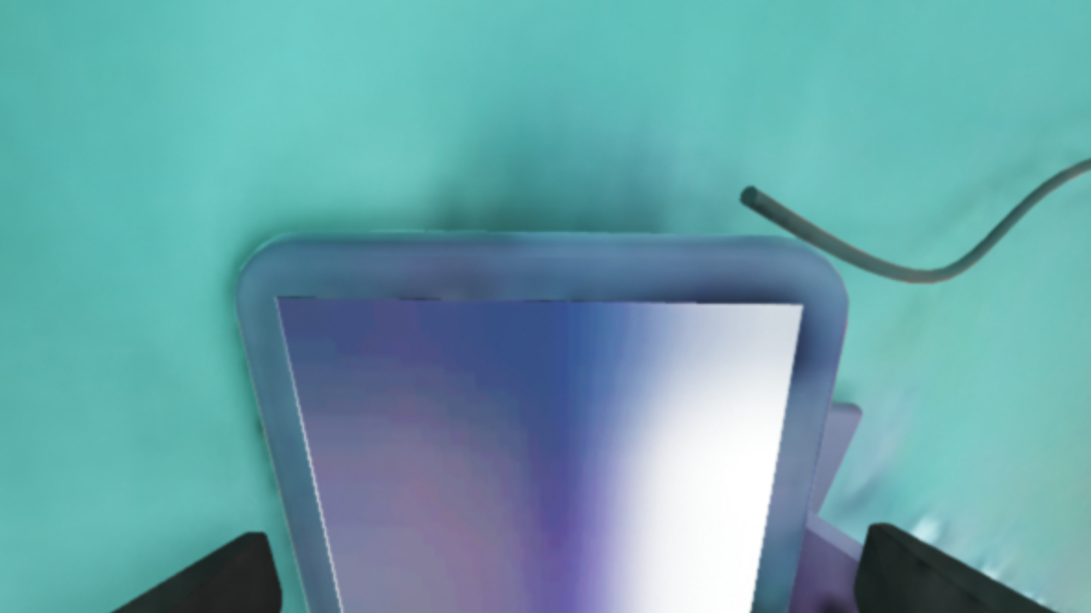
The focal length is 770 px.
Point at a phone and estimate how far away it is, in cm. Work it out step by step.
Pixel: (633, 573)
Edges: (298, 577), (794, 582)
Span in the image = sqrt((794 - 298)^2 + (582 - 577)^2) = 496 px
Actual span ≈ 8.1 cm
Depth = focal length * actual span / span in the image = 770 * 8.1 / 496 = 12.6 cm
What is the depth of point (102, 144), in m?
0.093
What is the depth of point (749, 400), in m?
0.106
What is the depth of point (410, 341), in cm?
10.4
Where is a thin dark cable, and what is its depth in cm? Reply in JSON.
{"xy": [804, 229], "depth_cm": 11.4}
